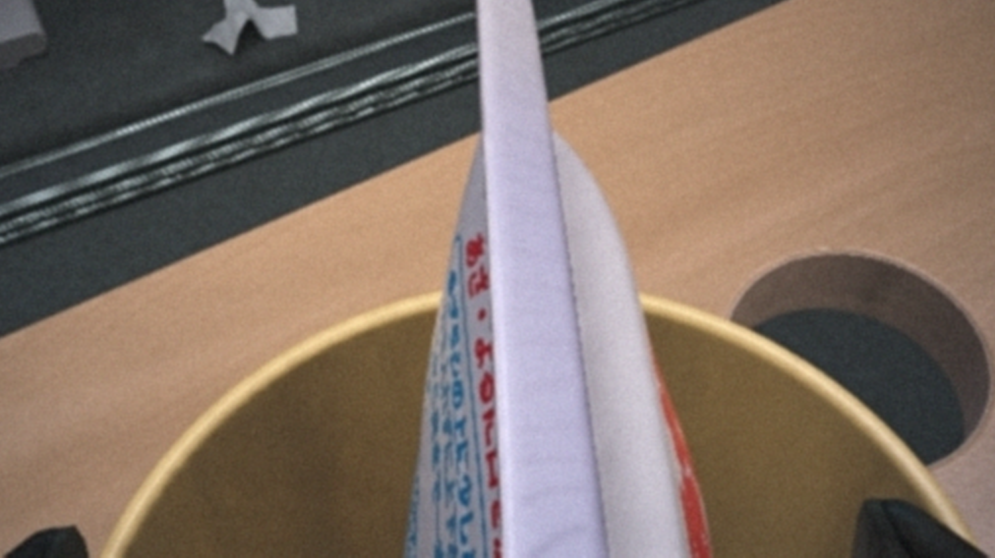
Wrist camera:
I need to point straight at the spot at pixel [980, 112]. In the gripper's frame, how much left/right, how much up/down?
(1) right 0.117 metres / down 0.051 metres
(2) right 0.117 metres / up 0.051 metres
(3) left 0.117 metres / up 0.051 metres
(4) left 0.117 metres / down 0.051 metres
(1) right 0.117 metres / down 0.051 metres
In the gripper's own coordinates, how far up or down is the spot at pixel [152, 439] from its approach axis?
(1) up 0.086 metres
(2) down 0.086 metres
(2) down 0.086 metres
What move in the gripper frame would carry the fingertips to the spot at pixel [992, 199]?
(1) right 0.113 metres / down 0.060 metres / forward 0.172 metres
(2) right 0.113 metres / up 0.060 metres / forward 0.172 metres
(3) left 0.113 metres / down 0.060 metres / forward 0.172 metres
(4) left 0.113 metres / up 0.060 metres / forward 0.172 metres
(1) right 0.113 metres / down 0.060 metres / forward 0.172 metres
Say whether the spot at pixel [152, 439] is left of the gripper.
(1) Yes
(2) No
(1) Yes
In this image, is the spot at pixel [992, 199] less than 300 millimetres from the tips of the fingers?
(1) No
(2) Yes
(2) Yes
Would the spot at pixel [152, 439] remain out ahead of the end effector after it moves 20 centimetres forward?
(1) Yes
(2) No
(2) No
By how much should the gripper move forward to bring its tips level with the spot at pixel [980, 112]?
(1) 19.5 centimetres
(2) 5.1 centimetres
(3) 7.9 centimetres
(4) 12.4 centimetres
(1) 19.5 centimetres
